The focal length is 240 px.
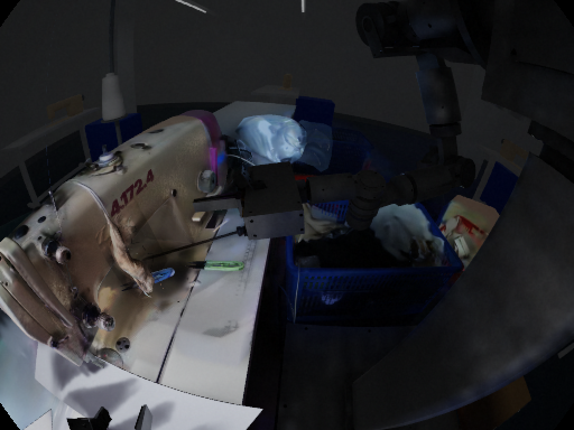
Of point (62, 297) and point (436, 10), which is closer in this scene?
point (62, 297)

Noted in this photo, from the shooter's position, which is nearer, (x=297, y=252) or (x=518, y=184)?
(x=518, y=184)

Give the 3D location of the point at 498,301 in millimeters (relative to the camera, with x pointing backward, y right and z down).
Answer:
(-158, 211, 87)

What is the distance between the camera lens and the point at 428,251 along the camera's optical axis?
73.5cm

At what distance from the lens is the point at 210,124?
1.465ft

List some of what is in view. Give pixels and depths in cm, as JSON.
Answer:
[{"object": "blue plastic basket", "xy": [394, 271], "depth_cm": 61.1}, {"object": "beige sewing machine", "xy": [59, 310], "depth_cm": 11.3}, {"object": "green thread snips", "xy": [207, 264], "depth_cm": 39.4}]

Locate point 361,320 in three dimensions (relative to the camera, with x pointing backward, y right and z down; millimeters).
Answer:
(-806, 283, 403)

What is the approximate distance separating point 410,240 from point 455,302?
0.577 metres

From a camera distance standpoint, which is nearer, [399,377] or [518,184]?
[518,184]

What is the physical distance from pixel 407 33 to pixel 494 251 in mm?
434

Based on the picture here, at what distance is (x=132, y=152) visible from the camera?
0.829 feet

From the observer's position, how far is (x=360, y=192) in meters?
0.387

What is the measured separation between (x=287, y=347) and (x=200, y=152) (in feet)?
1.790

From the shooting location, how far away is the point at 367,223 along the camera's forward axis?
45.1cm

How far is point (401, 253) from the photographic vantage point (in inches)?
30.50

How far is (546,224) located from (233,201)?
410 mm

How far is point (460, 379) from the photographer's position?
173 millimetres

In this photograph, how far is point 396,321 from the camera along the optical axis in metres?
0.845
